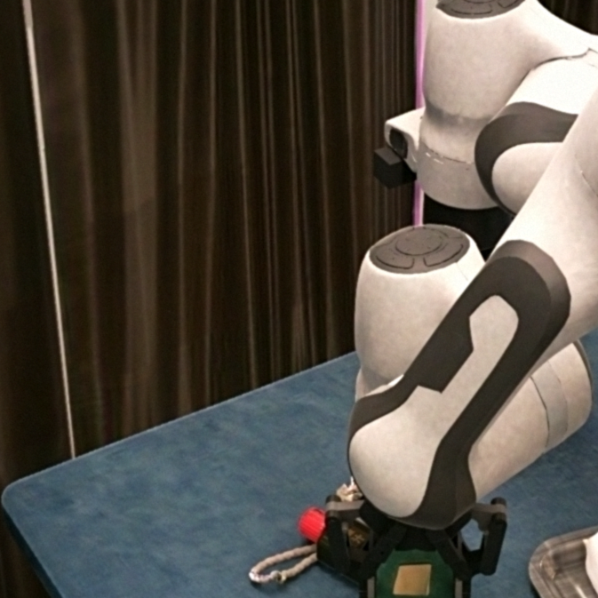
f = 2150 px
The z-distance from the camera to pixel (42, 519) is 1.8 metres.
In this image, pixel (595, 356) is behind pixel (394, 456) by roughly 0.6 metres.
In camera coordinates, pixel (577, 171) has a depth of 1.2 metres.
